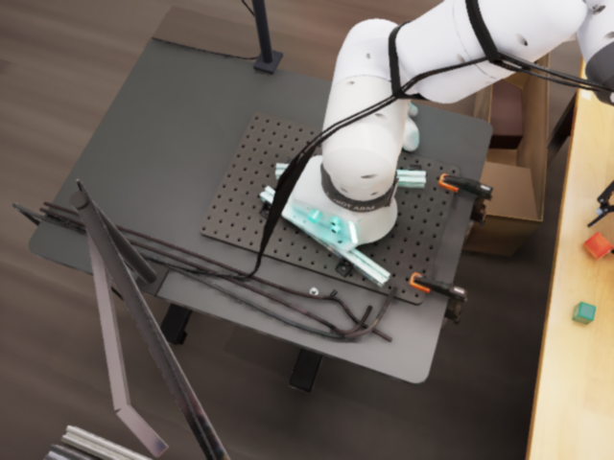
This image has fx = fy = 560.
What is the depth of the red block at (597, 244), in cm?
97.4
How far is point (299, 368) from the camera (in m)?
1.630
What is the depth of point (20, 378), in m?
1.768
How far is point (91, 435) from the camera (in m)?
1.628
